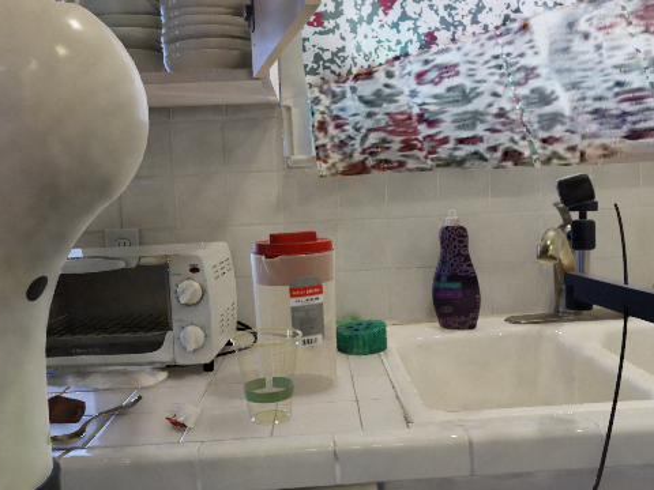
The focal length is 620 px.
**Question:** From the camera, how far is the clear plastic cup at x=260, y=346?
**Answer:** 75.9 centimeters, roughly.

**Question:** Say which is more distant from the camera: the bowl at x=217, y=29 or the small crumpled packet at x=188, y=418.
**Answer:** I think the bowl.

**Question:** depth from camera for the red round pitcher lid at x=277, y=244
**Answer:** Approximately 88.1 centimeters.

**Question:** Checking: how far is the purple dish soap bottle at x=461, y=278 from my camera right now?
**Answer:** It's 122.1 centimeters away.

